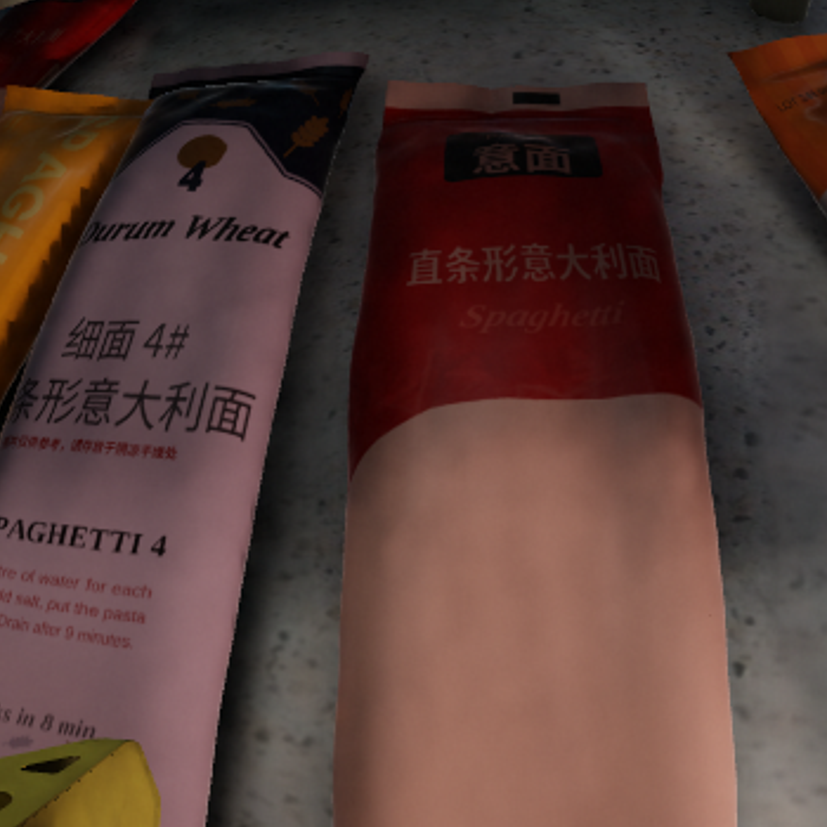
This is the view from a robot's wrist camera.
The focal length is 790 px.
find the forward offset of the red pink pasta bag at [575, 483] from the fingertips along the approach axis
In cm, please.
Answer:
Approximately 7 cm.
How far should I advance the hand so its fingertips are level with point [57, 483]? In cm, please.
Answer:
Roughly 8 cm.
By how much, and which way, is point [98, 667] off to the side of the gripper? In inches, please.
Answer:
That's 3 in to the left.
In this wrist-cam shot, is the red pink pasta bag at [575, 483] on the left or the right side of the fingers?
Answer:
Going by the photo, right.
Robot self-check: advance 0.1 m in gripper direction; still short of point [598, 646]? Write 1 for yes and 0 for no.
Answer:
0
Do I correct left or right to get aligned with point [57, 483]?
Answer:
Confirmed: left.
